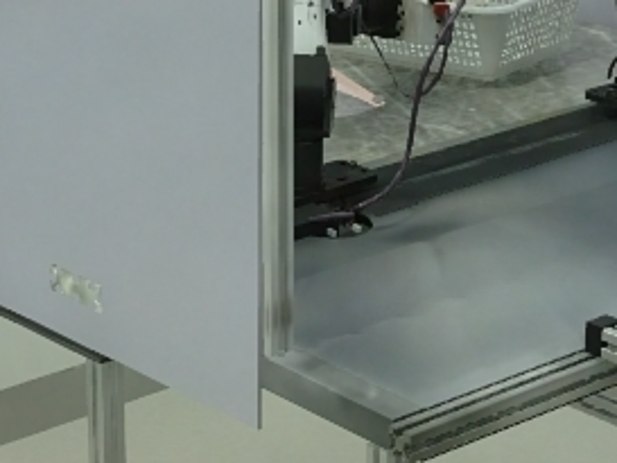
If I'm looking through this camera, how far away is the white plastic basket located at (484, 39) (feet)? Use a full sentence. The camera is separated from the white plastic basket located at (484, 39) by 10.6 feet.
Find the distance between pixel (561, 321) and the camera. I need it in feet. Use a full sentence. From the viewpoint of this photo, pixel (561, 321) is 8.3 feet away.
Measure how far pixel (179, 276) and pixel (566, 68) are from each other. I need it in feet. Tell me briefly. As the crow flies, pixel (179, 276) to pixel (566, 68) is 3.4 feet.
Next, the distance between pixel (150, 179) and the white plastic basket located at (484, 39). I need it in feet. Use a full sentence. A straight line from pixel (150, 179) to the white plastic basket located at (484, 39) would be 2.8 feet long.
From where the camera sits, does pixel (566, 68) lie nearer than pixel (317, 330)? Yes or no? no
